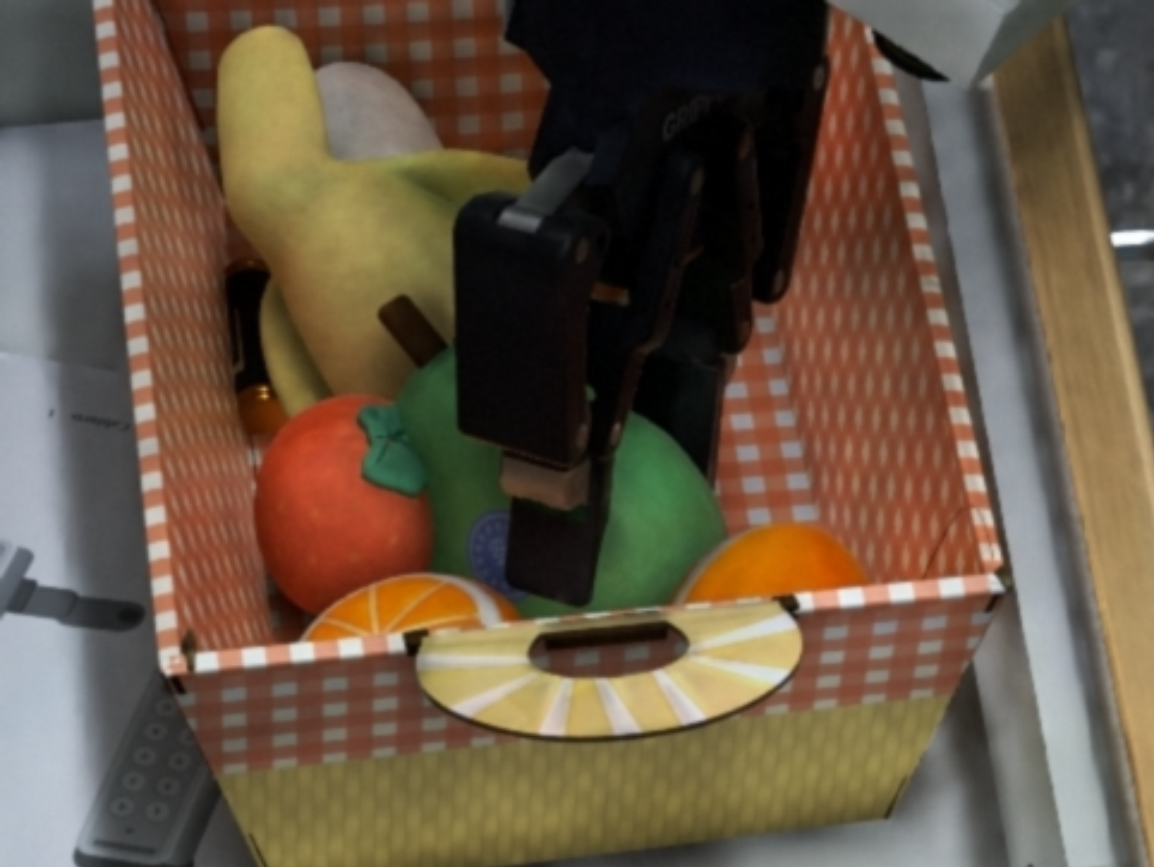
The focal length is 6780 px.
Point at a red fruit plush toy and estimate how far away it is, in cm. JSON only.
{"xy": [336, 484], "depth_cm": 150.8}
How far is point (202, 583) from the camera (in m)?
1.457
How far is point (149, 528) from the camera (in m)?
1.437
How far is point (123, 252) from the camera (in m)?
1.496
